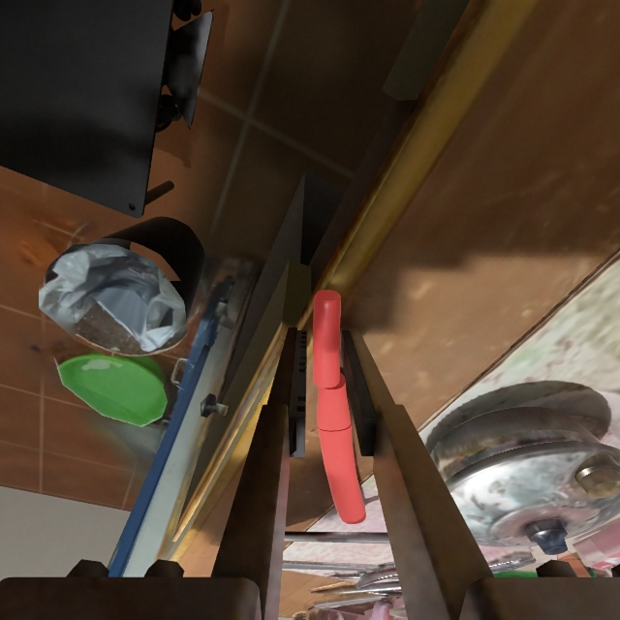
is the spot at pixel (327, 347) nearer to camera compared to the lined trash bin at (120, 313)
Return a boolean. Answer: True
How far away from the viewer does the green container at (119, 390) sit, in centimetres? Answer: 110.1
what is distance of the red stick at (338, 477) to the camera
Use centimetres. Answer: 16.5
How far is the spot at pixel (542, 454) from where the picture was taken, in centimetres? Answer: 11.8
